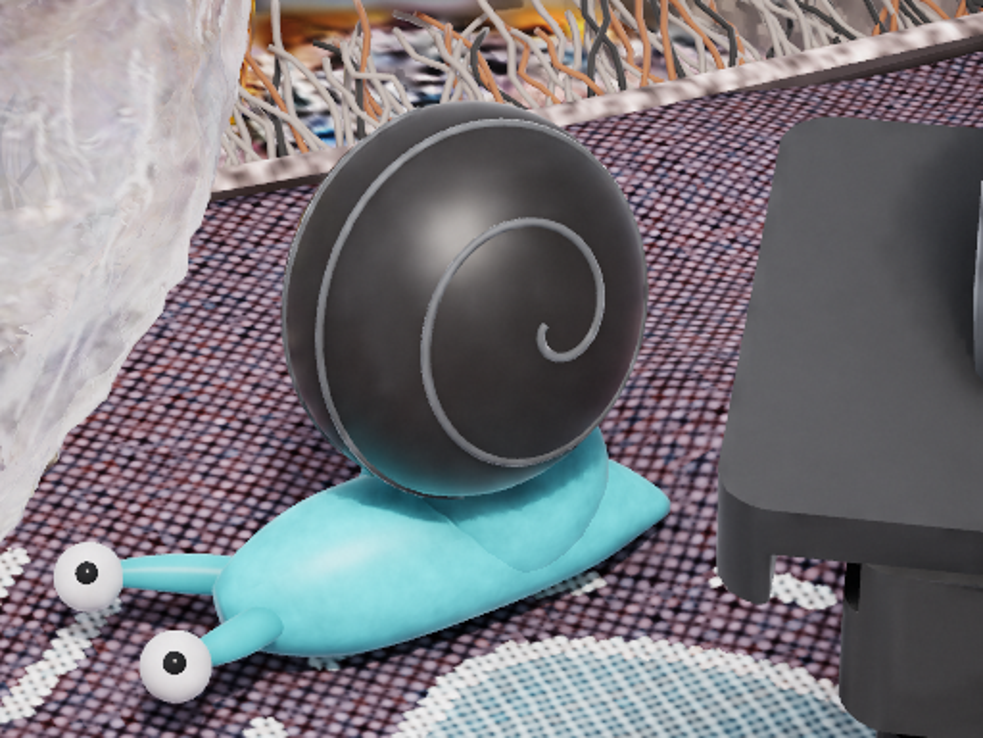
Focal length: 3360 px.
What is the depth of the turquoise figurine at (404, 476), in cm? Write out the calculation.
Actual span ≈ 9.6 cm
Edge pixels: (280, 655), (612, 179)
Apparent span = √((612 − 280)² + (655 − 179)²) = 580 px
Depth = focal length × actual span ÷ apparent span = 3360 × 9.6 ÷ 580 = 55.6 cm
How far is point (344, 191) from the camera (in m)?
0.53
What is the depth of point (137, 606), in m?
0.58
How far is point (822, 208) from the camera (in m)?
0.36
